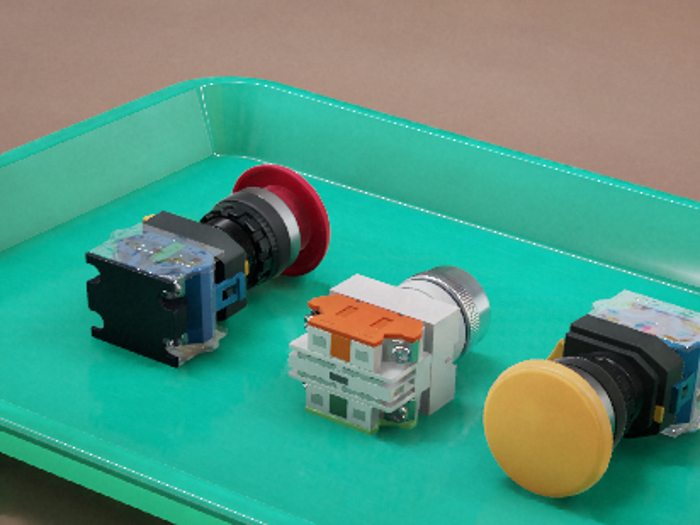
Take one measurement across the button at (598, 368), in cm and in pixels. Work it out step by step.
True size ~ 3.7 cm
Edge pixels: (573, 321), (636, 438)
Apparent size = sqrt((636 - 573)**2 + (438 - 321)**2) = 133 px
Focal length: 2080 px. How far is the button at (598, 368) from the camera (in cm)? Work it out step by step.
Depth = focal length * true size / apparent size = 2080 * 3.7 / 133 = 57.9 cm
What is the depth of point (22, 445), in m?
0.558
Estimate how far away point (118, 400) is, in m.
0.599
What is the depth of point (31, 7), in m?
0.927
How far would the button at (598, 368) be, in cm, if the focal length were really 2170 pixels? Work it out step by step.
Depth = focal length * true size / apparent size = 2170 * 3.7 / 133 = 60.4 cm
